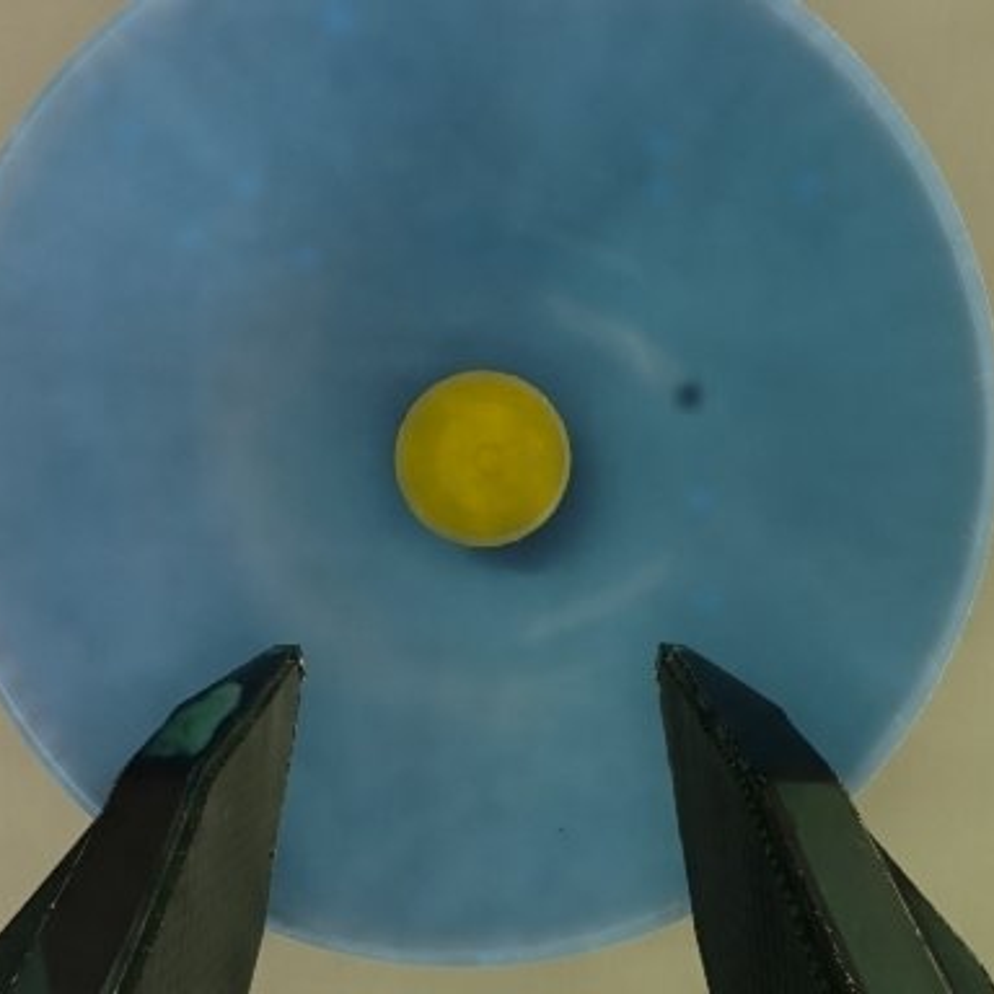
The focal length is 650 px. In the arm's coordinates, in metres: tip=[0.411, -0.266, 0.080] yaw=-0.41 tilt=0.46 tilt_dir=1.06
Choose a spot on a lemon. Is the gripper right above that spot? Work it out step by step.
Lemon: pixel (467, 428)
Spot straight below the gripper: (466, 581)
Offset right in the picture ≈ -0.001 m
Offset up in the picture ≈ 0.030 m
Picture right, in the arm's axes = (cos(yaw), sin(yaw)) = (cos(-0.41), sin(-0.41)) = (0.917, -0.399)
Picture up, in the arm's axes = (-sin(yaw), cos(yaw)) = (0.399, 0.917)
Move = offset right × picture right + offset up × picture up = -0.001 × (0.917, -0.399) + 0.030 × (0.399, 0.917) = (0.011, 0.028) m
New position = tip + move = (0.411, -0.266) + (0.011, 0.028) = (0.422, -0.238) m
Length of the move = √(0.011² + 0.028²) = 0.030 m
Lined up (within 0.02 m)? 0.030 ≥ 0.02, so no
